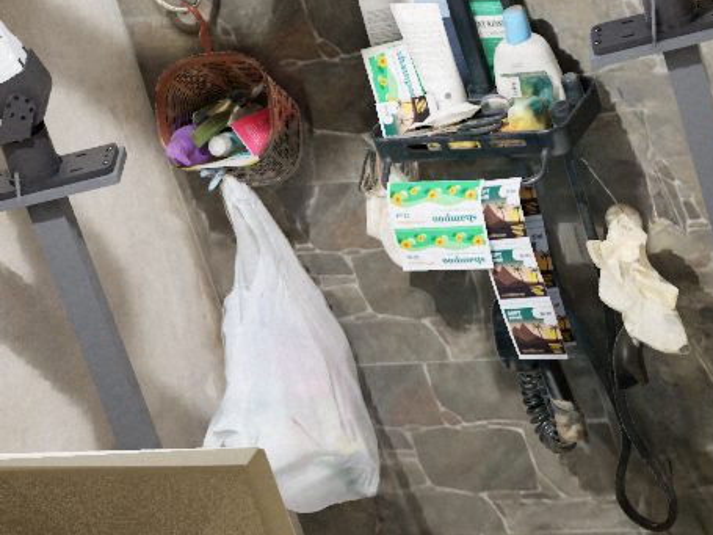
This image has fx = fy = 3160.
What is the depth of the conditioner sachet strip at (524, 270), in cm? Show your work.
Actual size ≈ 8.1 cm
Endpoints: (491, 279), (551, 263)
Apparent size = sqrt((551 - 491)^2 + (279 - 263)^2) = 62 px
Depth = focal length * actual size / apparent size = 3160 * 8.1 / 62 = 412.8 cm
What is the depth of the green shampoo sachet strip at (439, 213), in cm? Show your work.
Actual size ≈ 11.9 cm
Endpoints: (438, 181), (441, 269)
Apparent size = sqrt((441 - 438)^2 + (269 - 181)^2) = 88 px
Depth = focal length * actual size / apparent size = 3160 * 11.9 / 88 = 427.3 cm
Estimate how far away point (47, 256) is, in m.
3.877
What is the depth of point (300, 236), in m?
4.472
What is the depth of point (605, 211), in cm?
426.2
